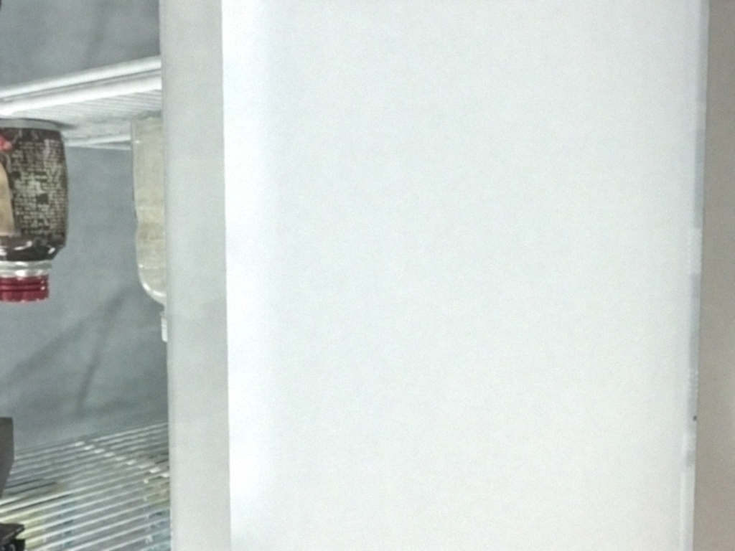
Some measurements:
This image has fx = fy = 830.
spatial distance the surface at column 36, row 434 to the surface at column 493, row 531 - 51.1 cm
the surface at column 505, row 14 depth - 40.5 cm
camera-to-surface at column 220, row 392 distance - 29.1 cm
